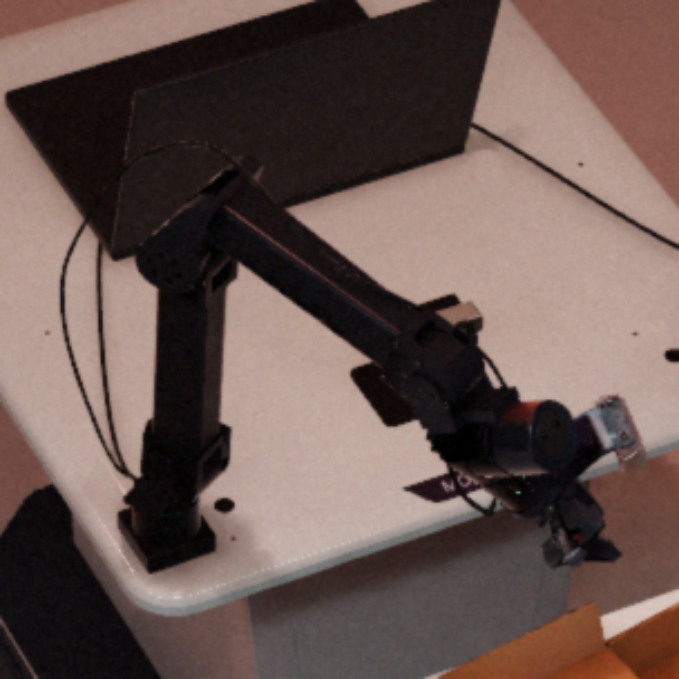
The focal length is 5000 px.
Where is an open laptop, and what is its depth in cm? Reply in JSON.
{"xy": [409, 99], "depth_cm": 477.6}
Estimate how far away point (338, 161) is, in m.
4.810
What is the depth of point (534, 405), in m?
4.107
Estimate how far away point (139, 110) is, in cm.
457.5
